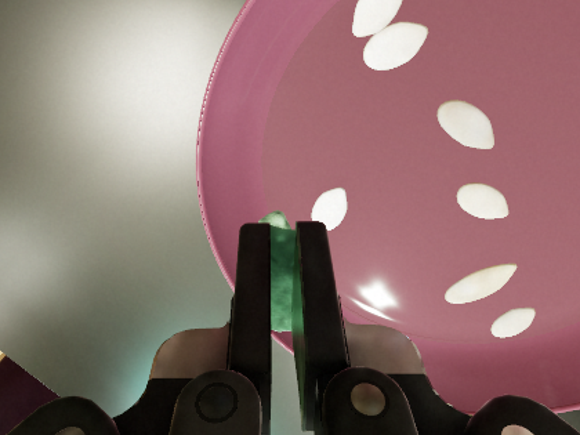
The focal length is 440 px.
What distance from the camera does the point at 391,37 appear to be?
13.0cm

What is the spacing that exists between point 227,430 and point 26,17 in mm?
156

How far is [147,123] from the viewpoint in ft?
0.52

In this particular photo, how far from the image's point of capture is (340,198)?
0.516 ft

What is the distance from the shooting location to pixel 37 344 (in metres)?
0.22

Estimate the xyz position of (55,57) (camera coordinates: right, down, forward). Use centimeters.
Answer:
(-8.5, -5.8, 15.0)

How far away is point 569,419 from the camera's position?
202 mm

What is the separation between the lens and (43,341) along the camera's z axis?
0.728ft

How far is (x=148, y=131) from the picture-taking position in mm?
160

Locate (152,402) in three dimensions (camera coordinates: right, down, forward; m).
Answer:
(-0.021, 0.027, 0.065)

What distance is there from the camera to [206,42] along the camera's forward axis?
0.466 ft
